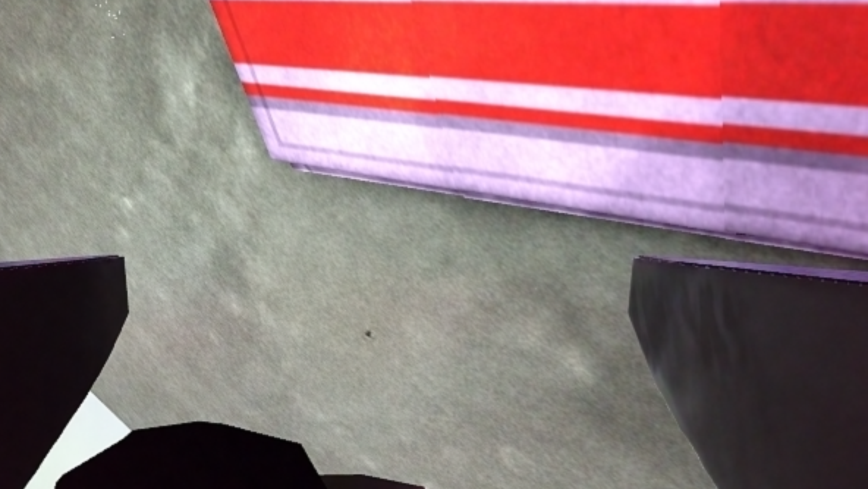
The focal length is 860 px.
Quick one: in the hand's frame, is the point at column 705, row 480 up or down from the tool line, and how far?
11 centimeters down

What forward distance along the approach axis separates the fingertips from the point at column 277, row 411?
23 centimeters

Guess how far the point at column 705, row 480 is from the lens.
26 centimeters

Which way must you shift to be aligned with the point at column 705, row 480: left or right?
right

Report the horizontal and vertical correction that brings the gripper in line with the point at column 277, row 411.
5 centimeters left / 17 centimeters down

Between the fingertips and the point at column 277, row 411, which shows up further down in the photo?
the point at column 277, row 411

